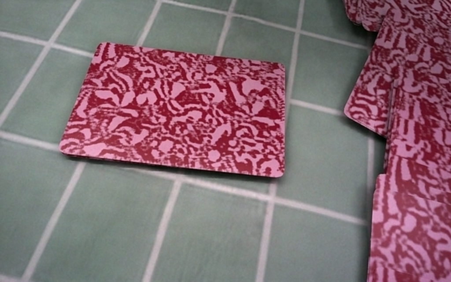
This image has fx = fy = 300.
Q1. What's your best estimate of how long the pink card at (114, 120) is (inches)?
A1. 3.4 in

Q2. Tell me which of the pink spread cards at (408, 54) and the pink card at (114, 120) is more distant from the lens.
A2. the pink spread cards

